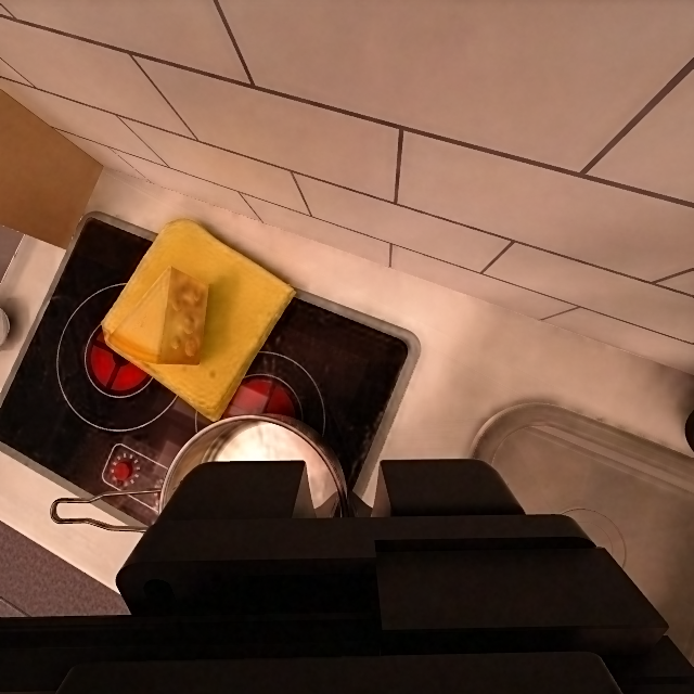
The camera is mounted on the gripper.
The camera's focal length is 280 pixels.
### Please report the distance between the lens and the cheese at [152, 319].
about 0.154 metres

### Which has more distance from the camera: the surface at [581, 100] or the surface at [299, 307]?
the surface at [299, 307]

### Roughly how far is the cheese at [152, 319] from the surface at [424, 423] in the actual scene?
about 0.172 metres

